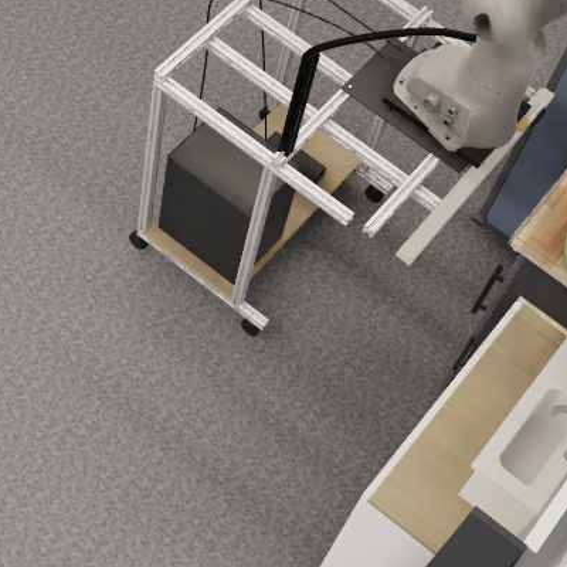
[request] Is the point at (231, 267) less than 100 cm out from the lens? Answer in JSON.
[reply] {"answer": false}
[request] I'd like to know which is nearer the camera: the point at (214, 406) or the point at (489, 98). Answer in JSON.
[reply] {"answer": "point at (489, 98)"}
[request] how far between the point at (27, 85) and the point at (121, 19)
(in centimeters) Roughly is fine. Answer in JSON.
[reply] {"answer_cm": 29}
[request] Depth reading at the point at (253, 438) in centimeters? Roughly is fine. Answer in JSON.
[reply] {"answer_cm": 259}
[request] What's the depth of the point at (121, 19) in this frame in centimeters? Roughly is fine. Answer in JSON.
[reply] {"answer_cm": 305}
